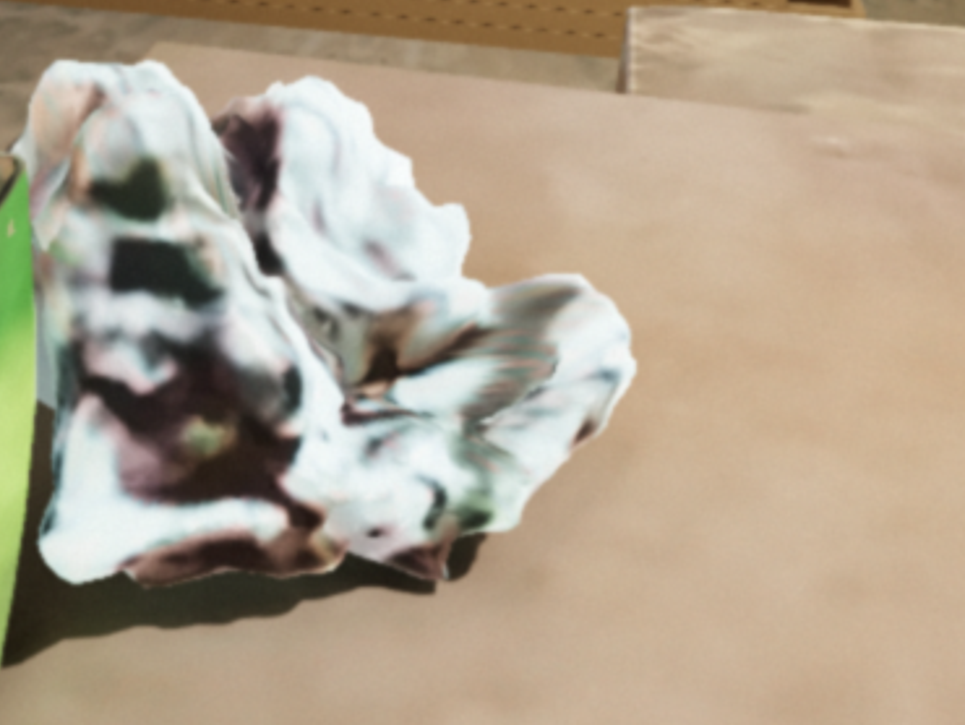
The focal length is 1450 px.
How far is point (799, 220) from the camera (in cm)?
35.2
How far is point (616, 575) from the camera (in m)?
0.24
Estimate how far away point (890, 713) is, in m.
0.22
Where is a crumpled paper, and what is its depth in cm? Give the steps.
Position in the image: (288, 264)
Opposite edges: (316, 78), (325, 570)
Apparent span = √((325 - 316)² + (570 - 78)²) = 492 px
Actual span ≈ 8.1 cm
Depth = focal length × actual span / apparent span = 1450 × 8.1 / 492 = 23.9 cm
